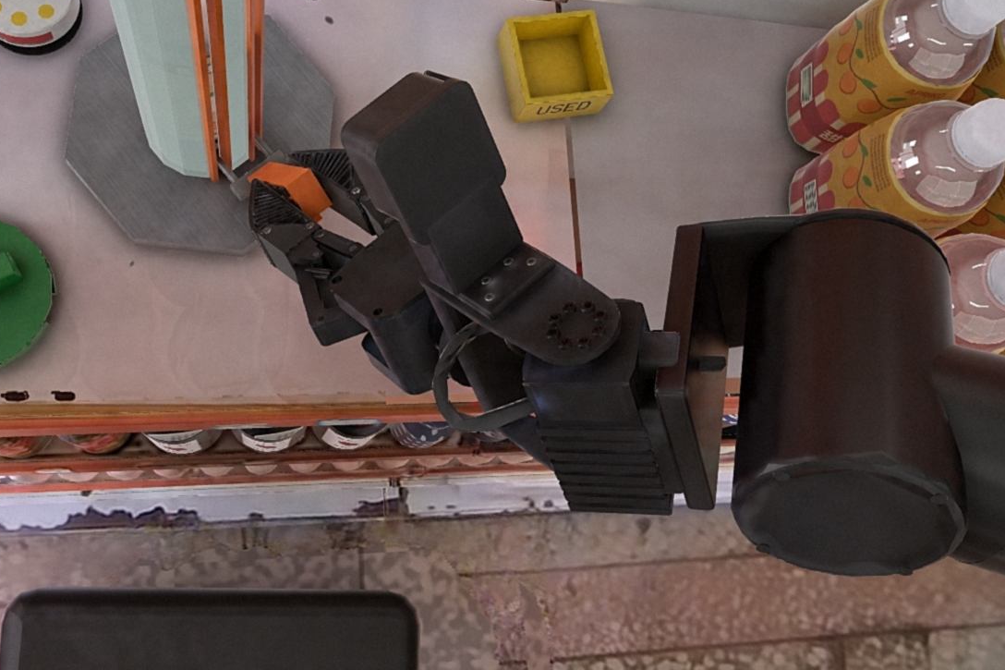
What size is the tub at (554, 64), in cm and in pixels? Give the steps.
Actual span ≈ 6.7 cm
Edges: (548, 13), (560, 117)
Apparent span = √((560 - 548)² + (117 - 13)²) = 105 px
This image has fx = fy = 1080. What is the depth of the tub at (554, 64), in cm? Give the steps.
Distance = focal length × actual span / apparent span = 1080 × 6.7 / 105 = 68.9 cm
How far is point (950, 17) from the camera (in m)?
0.603
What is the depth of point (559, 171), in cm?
71.3
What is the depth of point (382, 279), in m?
0.477
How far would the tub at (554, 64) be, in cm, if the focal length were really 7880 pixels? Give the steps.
Distance = focal length × actual span / apparent span = 7880 × 6.7 / 105 = 502.8 cm
